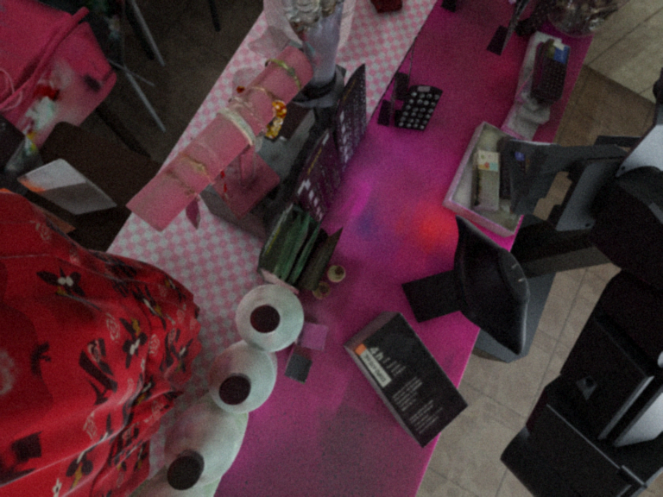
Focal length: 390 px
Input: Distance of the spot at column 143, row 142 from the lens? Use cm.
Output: 172.8 centimeters.
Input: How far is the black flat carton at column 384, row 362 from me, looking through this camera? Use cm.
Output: 58.6 centimeters.
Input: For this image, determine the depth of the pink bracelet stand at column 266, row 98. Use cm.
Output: 40.7 centimeters.
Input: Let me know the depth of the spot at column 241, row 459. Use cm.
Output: 62.7 centimeters.
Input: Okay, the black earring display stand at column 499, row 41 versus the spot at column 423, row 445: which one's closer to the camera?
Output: The spot at column 423, row 445.
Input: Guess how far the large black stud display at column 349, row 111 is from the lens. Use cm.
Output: 61.7 centimeters.
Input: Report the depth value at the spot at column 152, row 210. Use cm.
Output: 37.3 centimeters.
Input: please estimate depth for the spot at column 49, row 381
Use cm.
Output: 19.0 centimeters.
